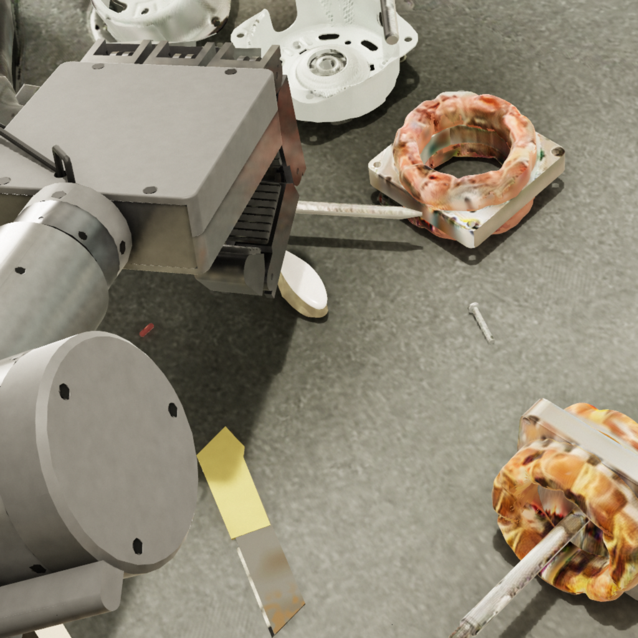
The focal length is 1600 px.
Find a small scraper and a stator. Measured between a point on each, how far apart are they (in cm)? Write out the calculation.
Small scraper: pixel (276, 577), depth ≈ 67.1 cm
Stator: pixel (469, 211), depth ≈ 75.6 cm
Difference in the image plane ≈ 18.3 cm
Depth difference = 75.6 - 67.1 = 8.5 cm
Straight-line distance = √(difference in the image plane² + depth difference²) = √(18.3² + 8.5²) = 20.2 cm
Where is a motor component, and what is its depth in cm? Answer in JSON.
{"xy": [387, 19], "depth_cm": 81.3}
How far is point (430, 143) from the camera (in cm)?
79.1
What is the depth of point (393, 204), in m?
0.788
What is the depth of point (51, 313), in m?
0.528
